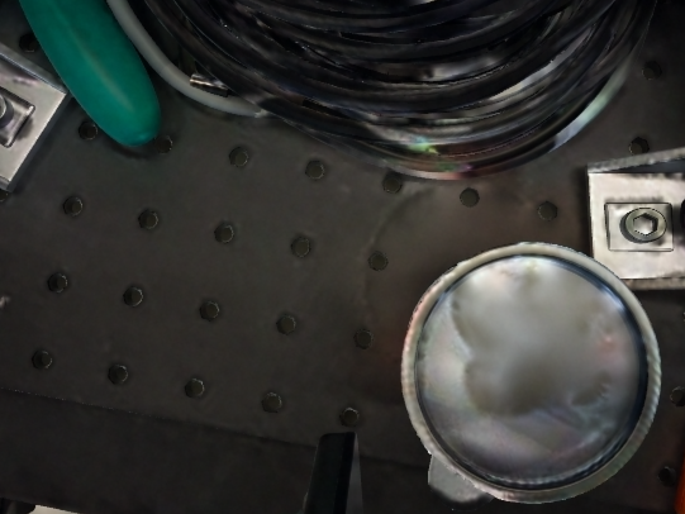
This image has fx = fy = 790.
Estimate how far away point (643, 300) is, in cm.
25.0
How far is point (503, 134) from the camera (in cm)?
23.2
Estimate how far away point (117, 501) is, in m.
0.26
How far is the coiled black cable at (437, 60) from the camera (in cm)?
24.5
